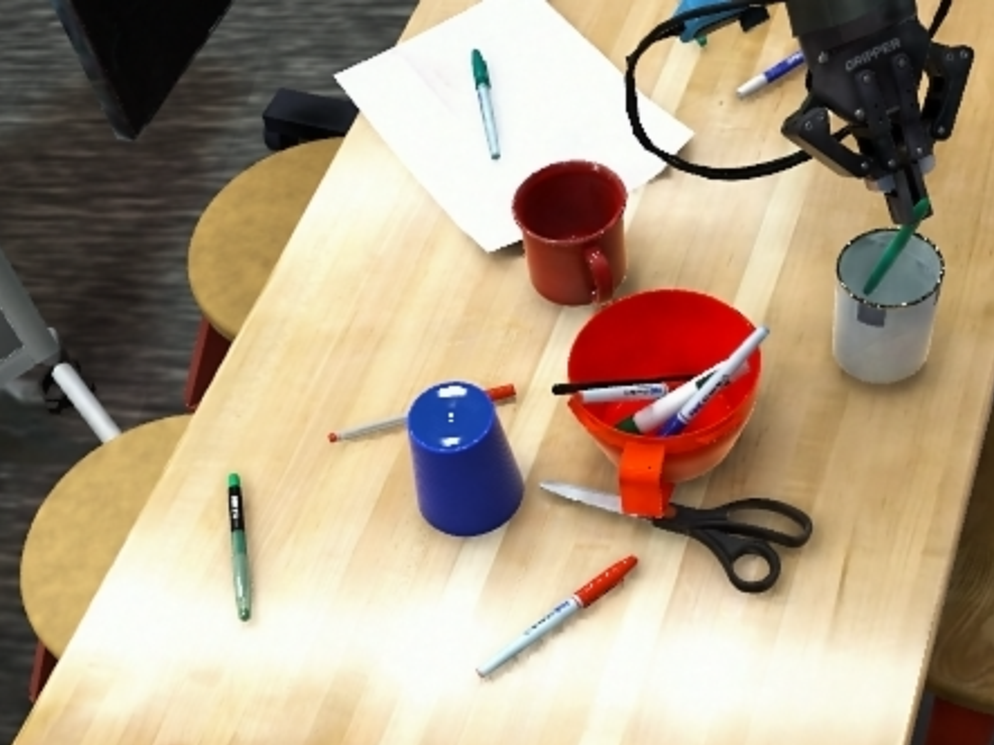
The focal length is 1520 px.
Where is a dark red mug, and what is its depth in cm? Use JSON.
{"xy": [588, 207], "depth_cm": 122.9}
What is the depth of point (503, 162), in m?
1.32
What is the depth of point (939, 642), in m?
1.36
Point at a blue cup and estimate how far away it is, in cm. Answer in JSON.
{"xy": [449, 420], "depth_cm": 106.5}
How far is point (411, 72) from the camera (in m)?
1.41
